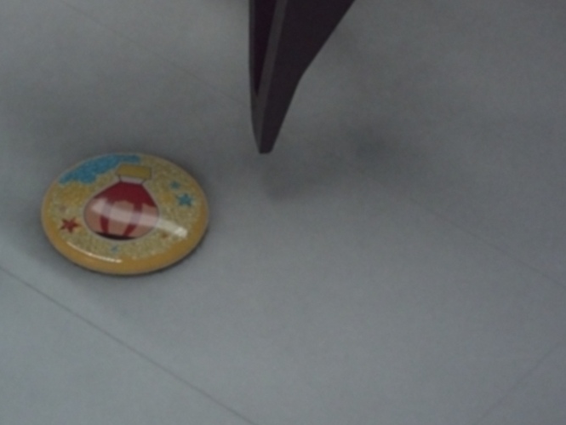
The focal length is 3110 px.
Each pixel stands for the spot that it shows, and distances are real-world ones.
The segment joining point (180, 212) and point (166, 221) has a length of 0.005 m.
The real-world distance between point (93, 163) and the round yellow badge located at (153, 205) is approximately 0.024 m.
The distance separating point (309, 53) and point (277, 60) is roughly 0.008 m.
The depth of the round yellow badge located at (153, 205) is 0.821 m.
The distance between the lens and point (180, 212) is 0.820 m.
The estimated depth of point (166, 221) from the camera is 0.817 m.
The distance between the lens and point (93, 163) is 0.833 m.
The camera is separated from point (168, 264) by 0.812 m.
